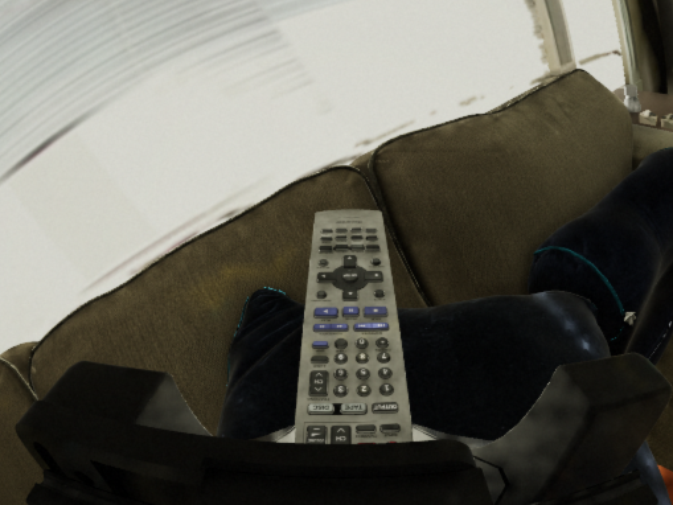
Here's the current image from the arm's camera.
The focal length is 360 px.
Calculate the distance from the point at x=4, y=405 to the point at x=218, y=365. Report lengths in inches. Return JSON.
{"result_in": 14.7}

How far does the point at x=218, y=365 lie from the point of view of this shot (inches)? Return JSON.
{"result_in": 15.4}

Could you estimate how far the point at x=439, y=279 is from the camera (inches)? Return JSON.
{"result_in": 19.4}

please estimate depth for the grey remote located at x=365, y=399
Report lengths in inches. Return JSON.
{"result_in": 5.7}

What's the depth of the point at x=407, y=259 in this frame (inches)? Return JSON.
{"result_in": 20.0}

